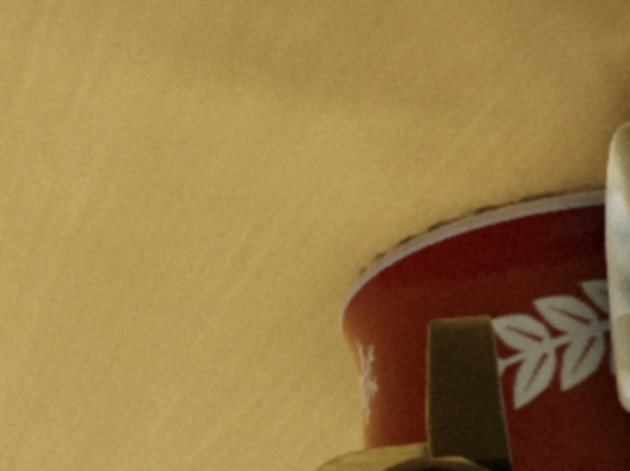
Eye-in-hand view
Q: how much further is point (235, 241) than point (193, 58) from the cam
Report lengths in centimeters. A rough figure will do.
A: around 5 centimeters
Q: In this image, which is closer: point (39, 23) or point (573, 386)?
A: point (39, 23)
Q: Determine the distance from point (573, 386) to point (39, 23). Report lengths in centimeters. A rough figure will do.
A: around 8 centimeters
Q: Depth to point (241, 184), please. Report lengths in centimeters. A rough figure will do.
A: around 20 centimeters
Q: Using depth, how far is point (193, 58) from point (37, 79)? Report lengths in centimeters. A rough figure will do.
A: around 2 centimeters
Q: Camera distance of point (50, 79)? Report lengths in centimeters. A rough figure will do.
A: around 18 centimeters
